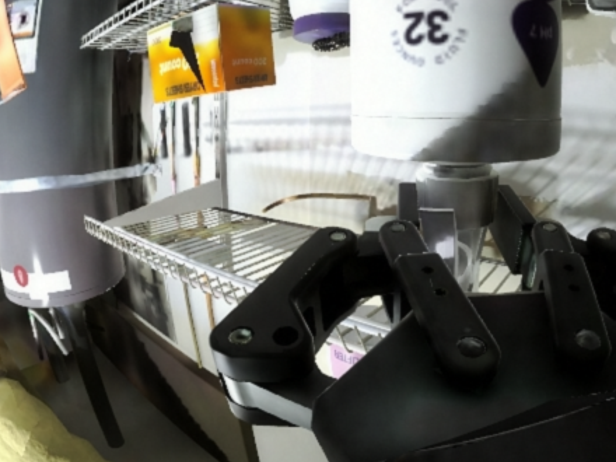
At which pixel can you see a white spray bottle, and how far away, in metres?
(423,3), 0.100 metres

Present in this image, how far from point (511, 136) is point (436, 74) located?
2.9cm

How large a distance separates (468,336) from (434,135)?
62mm

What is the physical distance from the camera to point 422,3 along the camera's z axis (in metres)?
0.100

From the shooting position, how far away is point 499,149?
0.106 meters

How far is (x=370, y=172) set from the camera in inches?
27.82

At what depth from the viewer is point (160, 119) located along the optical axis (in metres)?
1.144

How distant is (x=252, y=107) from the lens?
87.9 centimetres

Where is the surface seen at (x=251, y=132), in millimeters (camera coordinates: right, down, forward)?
(-132, -219, 897)

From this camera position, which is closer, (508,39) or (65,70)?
(508,39)

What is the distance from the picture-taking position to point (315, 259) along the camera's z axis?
0.358ft

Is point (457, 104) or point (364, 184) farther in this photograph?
point (364, 184)

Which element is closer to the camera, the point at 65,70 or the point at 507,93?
the point at 507,93

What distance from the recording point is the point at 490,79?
10.0 cm

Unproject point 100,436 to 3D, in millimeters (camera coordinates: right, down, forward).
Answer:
(-928, 869, 1464)

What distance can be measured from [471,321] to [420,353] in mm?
12

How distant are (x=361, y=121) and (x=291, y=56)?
0.718 meters

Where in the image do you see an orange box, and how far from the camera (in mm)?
(207, 44), 503 mm

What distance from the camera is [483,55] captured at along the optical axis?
0.098m
